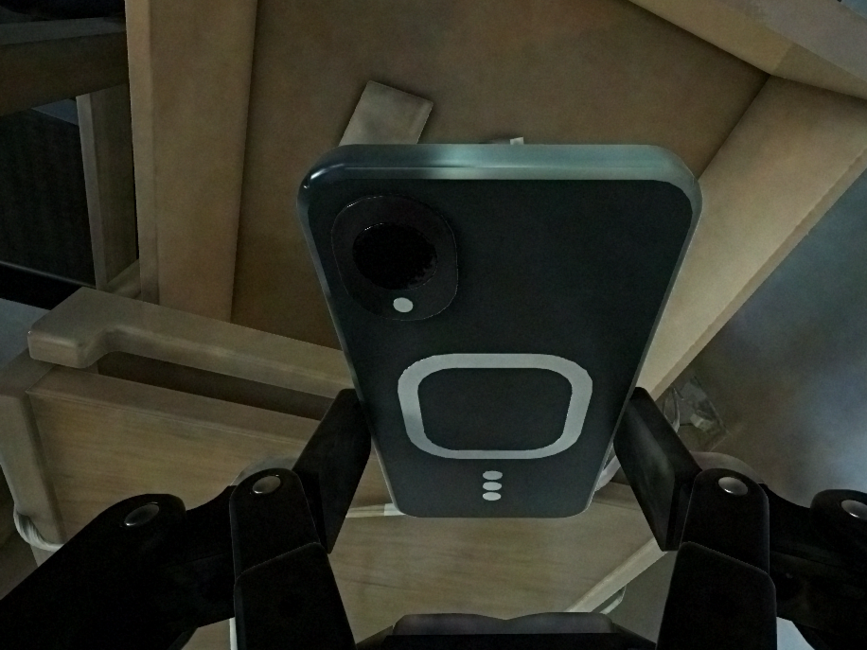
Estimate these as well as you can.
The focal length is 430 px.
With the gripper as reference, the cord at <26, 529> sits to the left.
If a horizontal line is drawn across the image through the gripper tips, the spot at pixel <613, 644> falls below it.
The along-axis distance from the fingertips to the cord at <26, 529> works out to 7.7 centimetres.
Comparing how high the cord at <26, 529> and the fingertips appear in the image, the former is lower.
